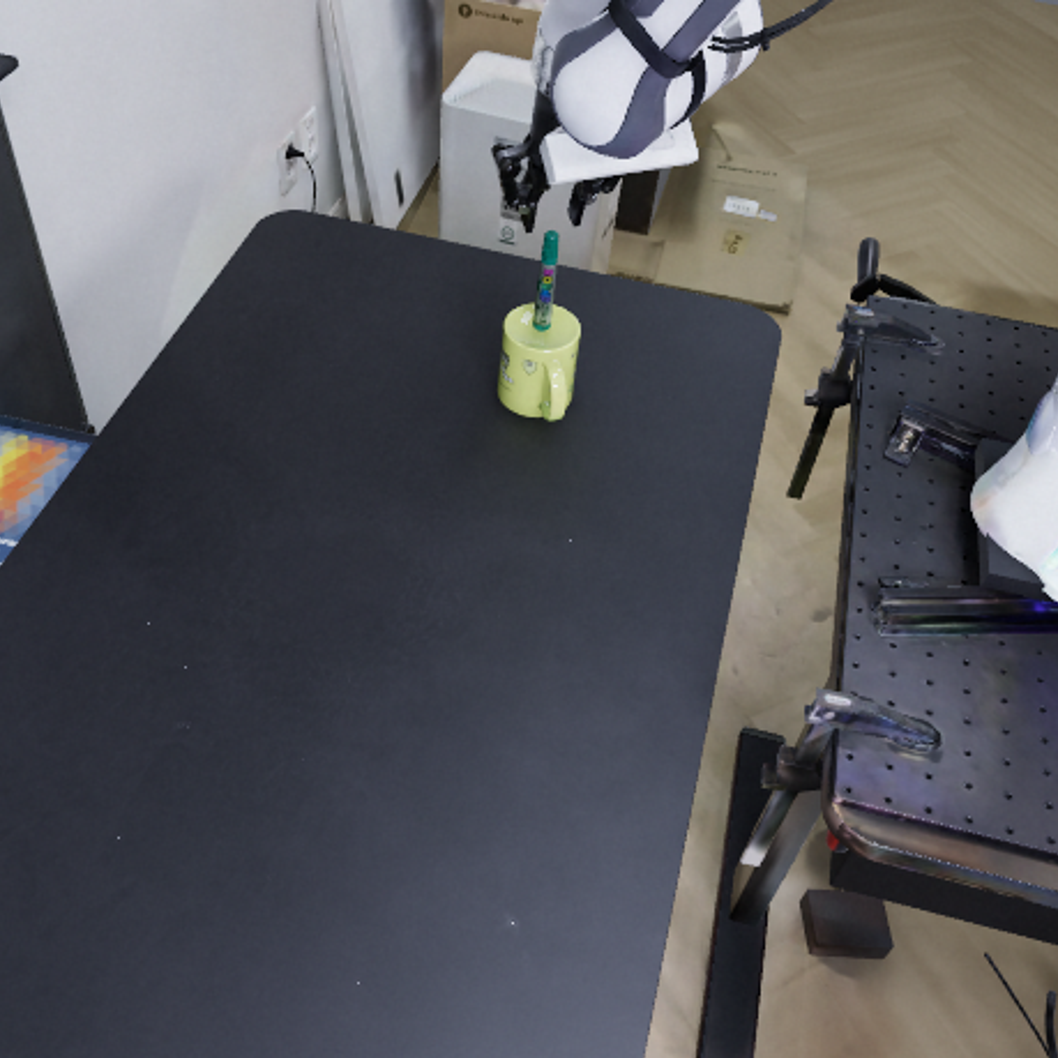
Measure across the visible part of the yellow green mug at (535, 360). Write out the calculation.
Actual size ≈ 8.3 cm
Opposite edges: (500, 356), (575, 366)
Size in the image = √((575 - 500)² + (366 - 356)²) = 76 px
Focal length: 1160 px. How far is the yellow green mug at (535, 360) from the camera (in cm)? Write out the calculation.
Depth = focal length × actual size / size in the image = 1160 × 8.3 / 76 = 126.7 cm
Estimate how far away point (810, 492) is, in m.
2.306
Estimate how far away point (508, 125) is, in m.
2.237
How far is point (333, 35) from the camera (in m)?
2.449
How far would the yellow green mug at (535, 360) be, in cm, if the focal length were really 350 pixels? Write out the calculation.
Depth = focal length × actual size / size in the image = 350 × 8.3 / 76 = 38.2 cm
